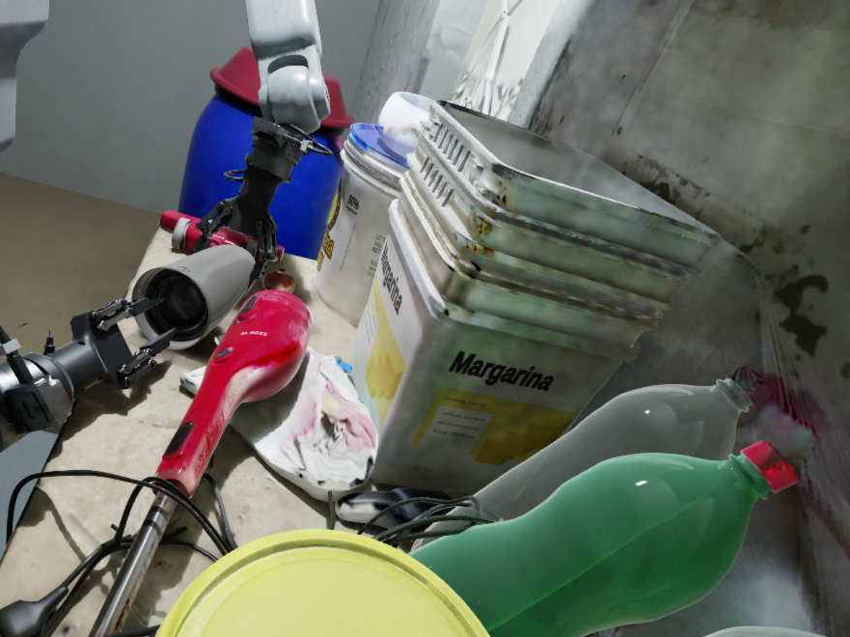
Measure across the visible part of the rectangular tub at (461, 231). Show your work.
Actual span ≈ 28.5 cm
Edge pixels: (412, 181), (660, 308)
Span in pixels = sqrt((660 - 412)^2 + (308 - 181)^2) = 279 px
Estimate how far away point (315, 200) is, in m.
2.112
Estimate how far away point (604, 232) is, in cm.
49.9
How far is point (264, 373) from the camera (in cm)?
62.5
